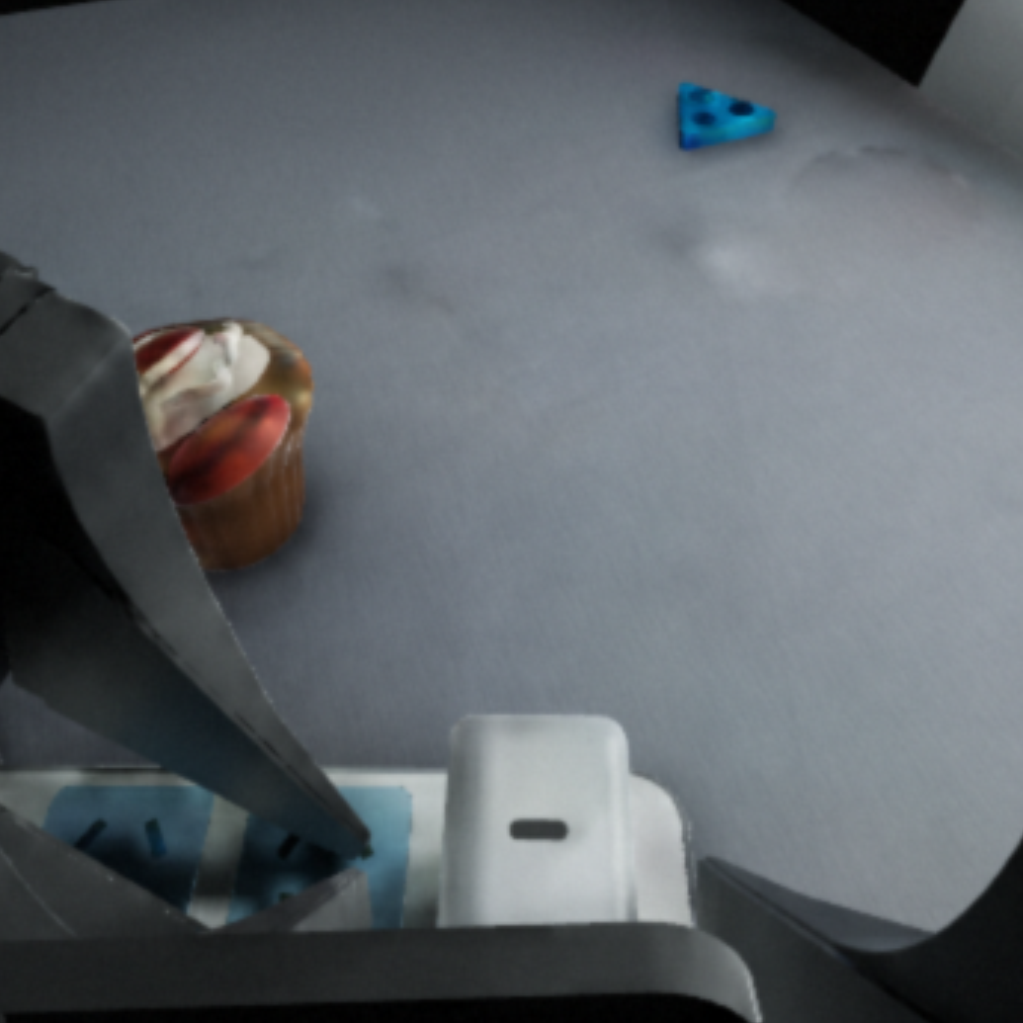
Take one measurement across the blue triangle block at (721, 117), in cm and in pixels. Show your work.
Real size ≈ 4.7 cm
Endpoints: (679, 117), (776, 117)
Size in pixels = 776 − 679 = 97 px
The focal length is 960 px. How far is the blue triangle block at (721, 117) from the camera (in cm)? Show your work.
Depth = focal length × real size ÷ size in pixels = 960 × 4.7 ÷ 97 = 46.5 cm
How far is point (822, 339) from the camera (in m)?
0.361
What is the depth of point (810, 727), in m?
0.251
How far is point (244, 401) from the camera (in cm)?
25.1
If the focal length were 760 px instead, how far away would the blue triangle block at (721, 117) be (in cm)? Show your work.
Depth = focal length × real size ÷ size in pixels = 760 × 4.7 ÷ 97 = 36.8 cm
